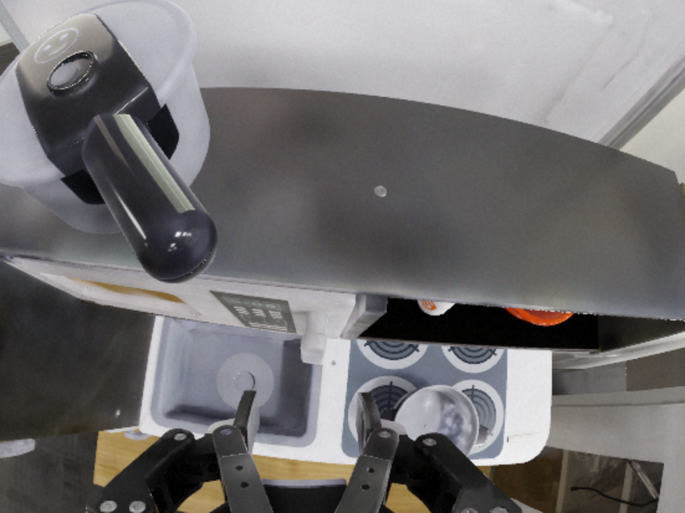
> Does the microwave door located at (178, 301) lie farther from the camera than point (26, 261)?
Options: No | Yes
Yes
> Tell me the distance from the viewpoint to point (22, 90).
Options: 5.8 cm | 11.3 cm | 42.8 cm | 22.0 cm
11.3 cm
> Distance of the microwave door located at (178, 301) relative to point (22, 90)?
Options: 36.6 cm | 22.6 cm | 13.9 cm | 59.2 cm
22.6 cm
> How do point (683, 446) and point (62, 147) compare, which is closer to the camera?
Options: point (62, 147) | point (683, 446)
point (62, 147)
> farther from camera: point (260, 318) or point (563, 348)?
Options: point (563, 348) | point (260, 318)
point (563, 348)
